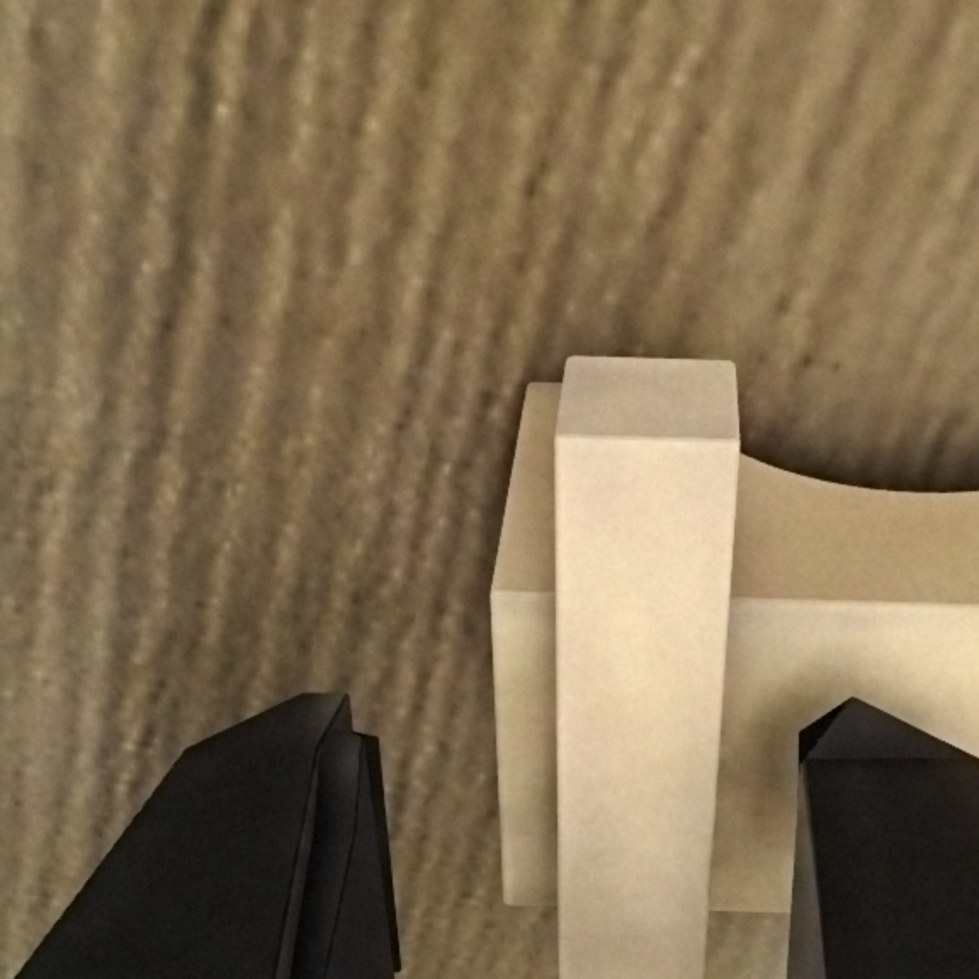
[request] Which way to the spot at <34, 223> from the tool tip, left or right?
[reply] Left, that's it.
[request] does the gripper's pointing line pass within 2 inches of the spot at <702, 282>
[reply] Yep
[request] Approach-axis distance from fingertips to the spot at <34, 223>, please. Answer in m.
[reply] Looks like 0.035 metres.
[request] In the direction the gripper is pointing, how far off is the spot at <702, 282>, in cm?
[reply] About 3.4 centimetres.
